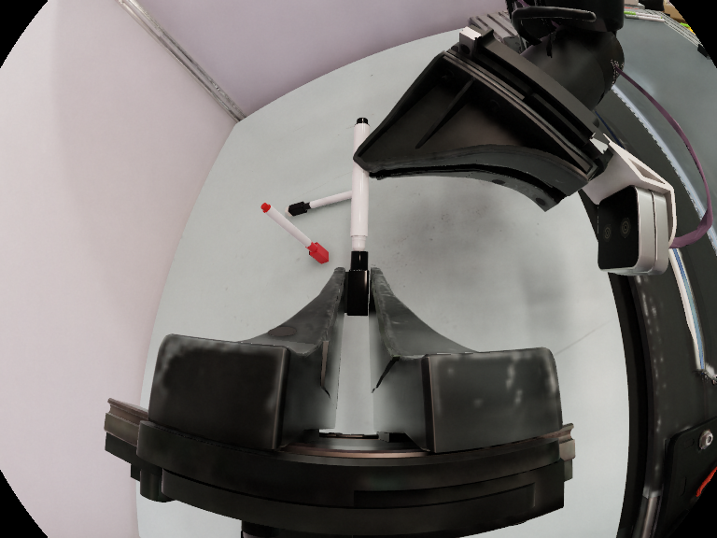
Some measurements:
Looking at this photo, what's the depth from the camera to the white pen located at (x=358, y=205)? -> 5.7 in
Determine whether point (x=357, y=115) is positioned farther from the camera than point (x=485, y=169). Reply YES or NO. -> YES
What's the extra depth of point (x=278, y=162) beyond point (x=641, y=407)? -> 13.8 in
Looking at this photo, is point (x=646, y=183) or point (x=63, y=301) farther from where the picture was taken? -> point (x=63, y=301)
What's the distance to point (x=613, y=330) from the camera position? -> 6.1 in
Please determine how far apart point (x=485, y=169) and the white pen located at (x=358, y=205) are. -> 2.9 in
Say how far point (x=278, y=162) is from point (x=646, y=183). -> 20.0 in
